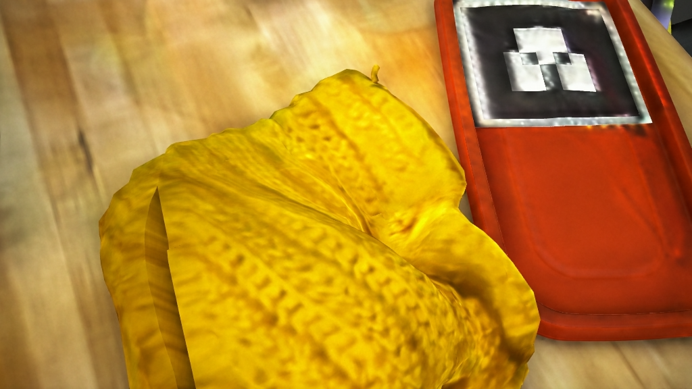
point <307, 258> depth (from camera) ... 10.2 inches
point-to-point distance point <230, 142>–point <304, 345> ... 5.0 inches
point <304, 345> distance from lens ... 9.6 inches
true distance point <457, 222> to point <466, 302> ... 1.3 inches
point <658, 192> depth from viewpoint ... 14.7 inches
